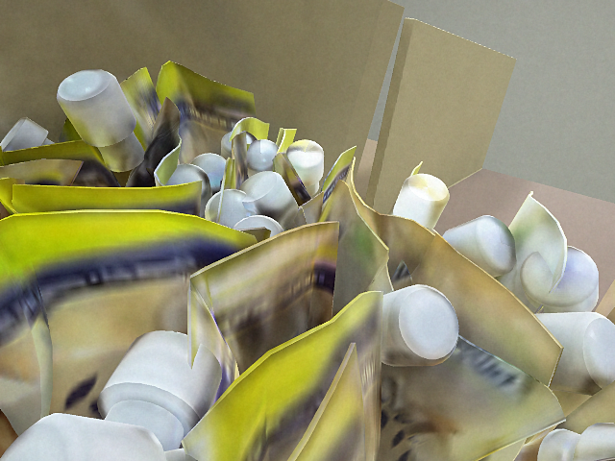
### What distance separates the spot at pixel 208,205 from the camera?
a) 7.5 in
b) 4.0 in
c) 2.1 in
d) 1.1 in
a

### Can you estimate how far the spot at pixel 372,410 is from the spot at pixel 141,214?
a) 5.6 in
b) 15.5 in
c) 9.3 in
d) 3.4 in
d

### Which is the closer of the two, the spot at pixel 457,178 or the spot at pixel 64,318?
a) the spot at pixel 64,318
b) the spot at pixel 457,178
a

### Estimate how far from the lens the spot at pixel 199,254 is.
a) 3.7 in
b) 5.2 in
b

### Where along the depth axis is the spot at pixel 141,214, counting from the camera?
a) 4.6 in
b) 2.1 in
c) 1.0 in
a

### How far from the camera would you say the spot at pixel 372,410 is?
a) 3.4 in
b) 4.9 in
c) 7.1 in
b

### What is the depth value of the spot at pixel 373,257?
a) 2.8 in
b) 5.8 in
b

